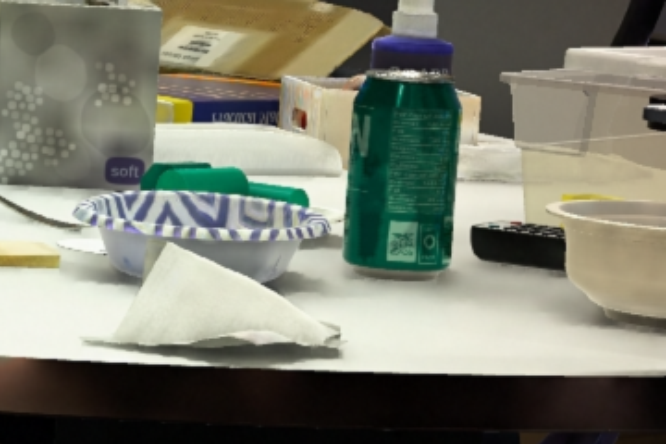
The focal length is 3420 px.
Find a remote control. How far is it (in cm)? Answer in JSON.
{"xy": [504, 243], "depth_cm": 215.2}
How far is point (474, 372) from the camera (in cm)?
172.4
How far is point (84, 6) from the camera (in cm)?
242.9
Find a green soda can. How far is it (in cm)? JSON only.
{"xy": [389, 224], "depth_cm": 204.3}
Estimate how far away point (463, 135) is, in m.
2.723
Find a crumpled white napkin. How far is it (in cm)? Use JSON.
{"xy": [221, 306], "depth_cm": 174.0}
